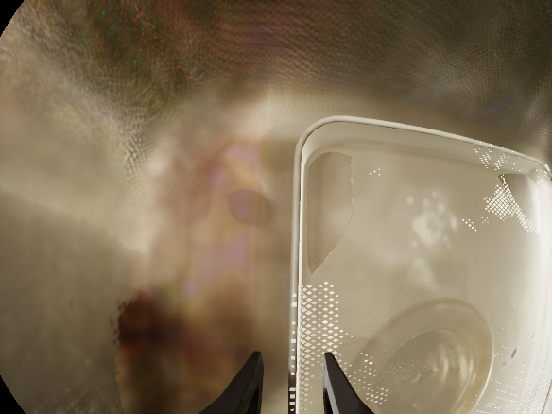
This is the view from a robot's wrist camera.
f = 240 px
### What left/right and up/down correction puts the container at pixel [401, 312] dead ahead of the jaws? Measure in centimetres. Roughly is fine. Answer in a sentence.
Slide 6cm right and 0cm up.

### remaining gripper advance to the container? Measure in centimetres. Roughly is fine. Tell me briefly.
Still 3cm.

### The spot at pixel [145, 215], relative to the gripper: left side or right side? Tell me briefly.
Left, judging by the image.

### Which is closer to the end-of-arm tool, the spot at pixel [140, 209] or the spot at pixel [477, 111]? Answer in a sentence.
Closer one's the spot at pixel [140, 209].

### Along the tool's pointing axis, how far past the tip is the spot at pixel [145, 215]? Measure in centimetres. Roughly is fine. Tell me briefly.
Looks like 3cm.

### How much do I need to move up or down, in my own frame, to center the gripper on the spot at pixel [145, 215]? Measure in centimetres. Roughly is fine. Answer in a sentence.
It's 6cm up.

